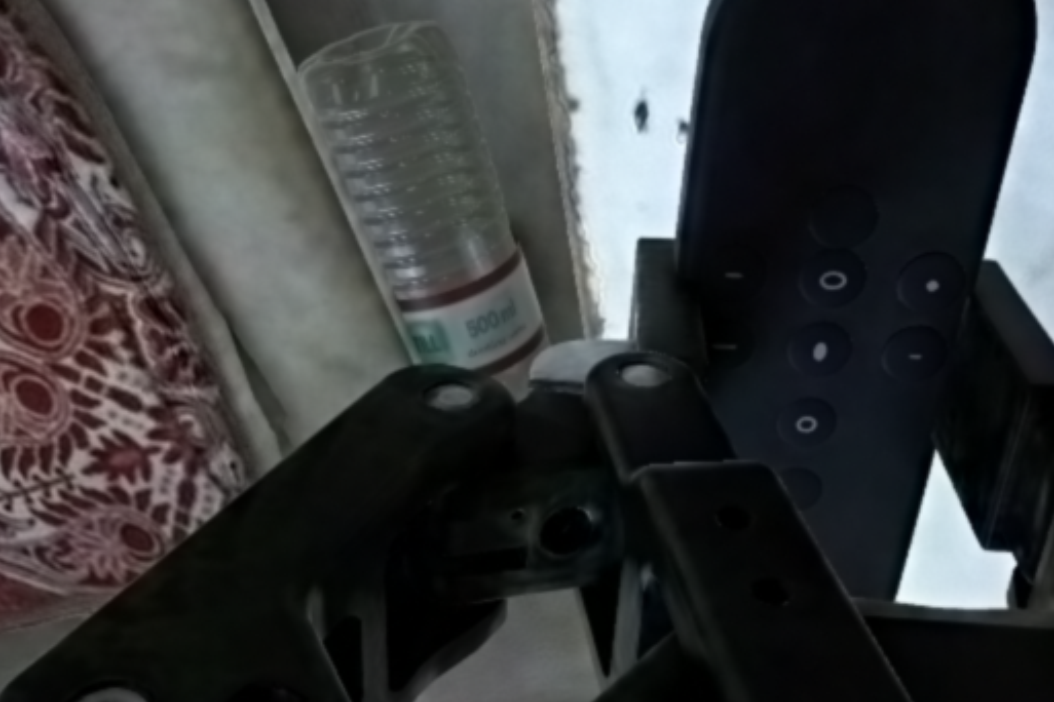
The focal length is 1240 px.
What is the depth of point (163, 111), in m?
0.438
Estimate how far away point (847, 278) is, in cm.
15.0
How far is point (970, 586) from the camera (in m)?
0.280
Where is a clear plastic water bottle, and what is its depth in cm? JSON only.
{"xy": [469, 319], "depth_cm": 50.1}
